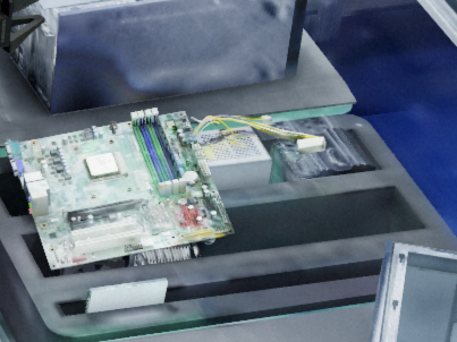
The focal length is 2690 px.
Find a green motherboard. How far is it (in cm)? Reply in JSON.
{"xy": [89, 174], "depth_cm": 354.9}
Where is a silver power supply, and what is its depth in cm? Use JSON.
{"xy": [231, 153], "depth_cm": 359.2}
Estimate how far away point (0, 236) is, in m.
3.482
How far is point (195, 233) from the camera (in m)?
3.454
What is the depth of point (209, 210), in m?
3.490
